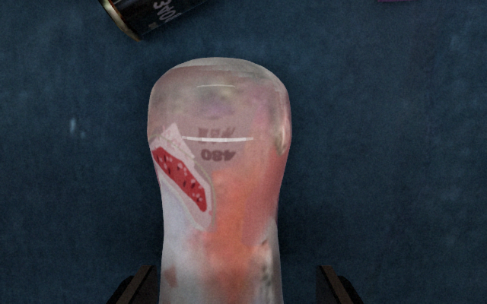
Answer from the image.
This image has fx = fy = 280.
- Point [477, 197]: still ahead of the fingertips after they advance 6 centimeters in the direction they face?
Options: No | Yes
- No
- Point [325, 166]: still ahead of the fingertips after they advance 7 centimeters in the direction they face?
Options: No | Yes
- No
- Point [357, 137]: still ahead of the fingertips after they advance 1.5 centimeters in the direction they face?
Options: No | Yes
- Yes
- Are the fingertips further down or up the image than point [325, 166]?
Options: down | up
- down
